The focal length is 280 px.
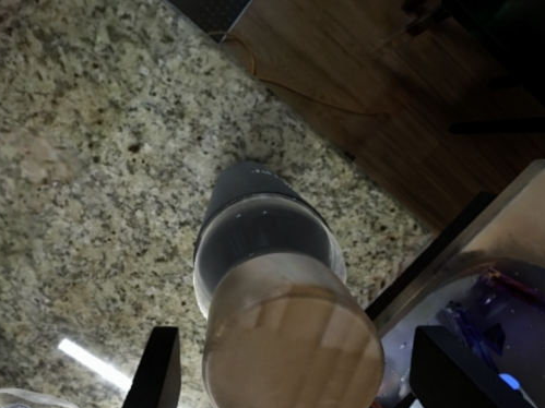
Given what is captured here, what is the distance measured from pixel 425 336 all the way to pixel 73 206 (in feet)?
1.045

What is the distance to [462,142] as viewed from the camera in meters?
1.329

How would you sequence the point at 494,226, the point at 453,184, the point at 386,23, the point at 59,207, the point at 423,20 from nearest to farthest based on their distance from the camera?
1. the point at 59,207
2. the point at 494,226
3. the point at 423,20
4. the point at 386,23
5. the point at 453,184

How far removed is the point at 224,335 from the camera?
7.1 cm

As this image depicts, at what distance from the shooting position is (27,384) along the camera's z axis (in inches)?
12.26

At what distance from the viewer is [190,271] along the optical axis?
308 millimetres

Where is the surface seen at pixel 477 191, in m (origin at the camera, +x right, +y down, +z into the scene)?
(0.891, -0.066, 1.400)

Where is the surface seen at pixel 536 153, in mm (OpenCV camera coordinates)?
(1124, -233, 1396)

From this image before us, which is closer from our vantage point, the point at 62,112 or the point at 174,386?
the point at 174,386

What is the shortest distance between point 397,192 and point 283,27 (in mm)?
860

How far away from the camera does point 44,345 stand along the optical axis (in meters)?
0.302

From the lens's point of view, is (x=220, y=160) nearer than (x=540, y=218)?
Yes

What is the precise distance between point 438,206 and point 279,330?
1.502 m

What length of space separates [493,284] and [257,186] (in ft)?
1.270

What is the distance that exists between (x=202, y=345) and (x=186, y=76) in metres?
0.306

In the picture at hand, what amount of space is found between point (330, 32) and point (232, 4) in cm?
40.5

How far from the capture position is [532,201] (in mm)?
410

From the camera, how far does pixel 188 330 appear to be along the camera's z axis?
0.326 meters

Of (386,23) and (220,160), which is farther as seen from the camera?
(386,23)

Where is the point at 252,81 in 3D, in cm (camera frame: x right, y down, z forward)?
(-2.4, -12.3, 27.0)

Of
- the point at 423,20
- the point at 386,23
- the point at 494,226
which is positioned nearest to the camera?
the point at 494,226

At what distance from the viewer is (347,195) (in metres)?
0.315

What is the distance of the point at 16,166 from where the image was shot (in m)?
0.249
